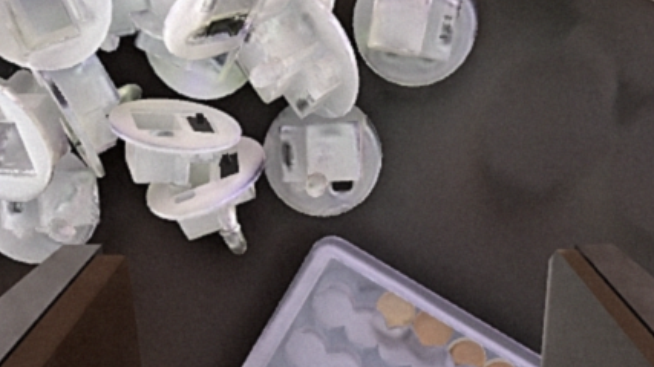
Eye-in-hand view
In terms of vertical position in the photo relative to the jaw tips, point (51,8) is further up.
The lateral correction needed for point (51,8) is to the left.
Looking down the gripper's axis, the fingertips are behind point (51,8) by 4.6 inches.
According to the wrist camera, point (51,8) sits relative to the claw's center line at 1.1 inches up.
